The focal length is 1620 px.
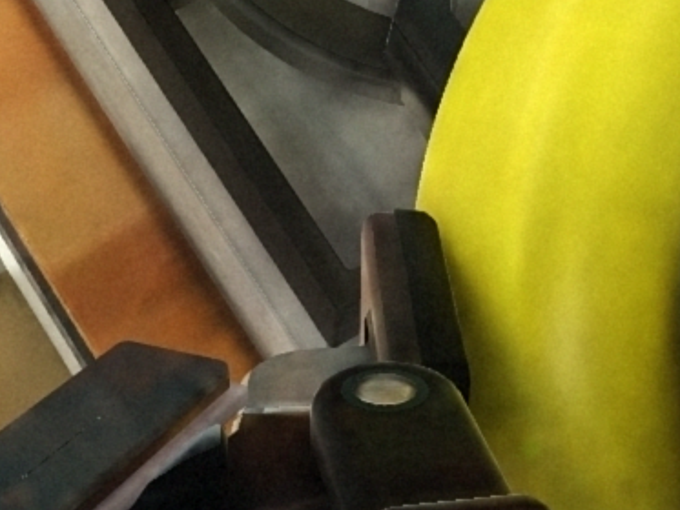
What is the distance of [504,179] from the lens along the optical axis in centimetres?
15.7

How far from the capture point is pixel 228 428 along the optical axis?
26.9 cm

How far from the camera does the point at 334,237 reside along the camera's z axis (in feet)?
0.871

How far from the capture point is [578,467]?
0.503 feet

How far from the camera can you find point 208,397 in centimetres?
11.9

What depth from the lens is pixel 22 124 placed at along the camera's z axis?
28.4 centimetres

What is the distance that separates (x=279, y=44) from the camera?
0.272 meters

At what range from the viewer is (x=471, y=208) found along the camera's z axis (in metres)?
0.159

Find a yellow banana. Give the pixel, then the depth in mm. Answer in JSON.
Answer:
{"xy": [591, 139], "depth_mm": 155}
